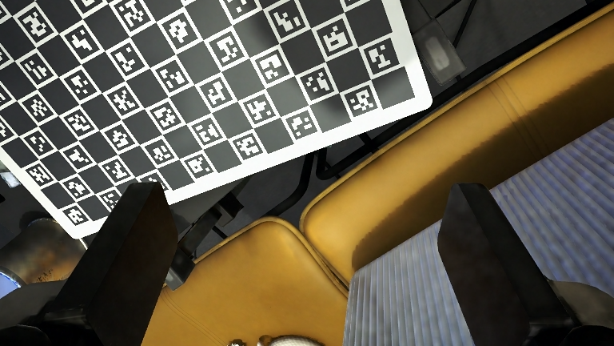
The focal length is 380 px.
Seen from the camera, the point at (450, 271) lies at a depth of 9.1 cm.
Seen from the camera, the point at (516, 336) lies at a depth of 6.3 cm.
Seen from the camera, the point at (98, 4) lies at a depth of 21.8 cm.
Seen from the camera, the point at (508, 235) lies at a depth of 7.3 cm.
Seen from the camera, the point at (313, 301) lies at a depth of 41.4 cm.
Seen from the camera, the point at (38, 7) lies at a depth of 22.3 cm.
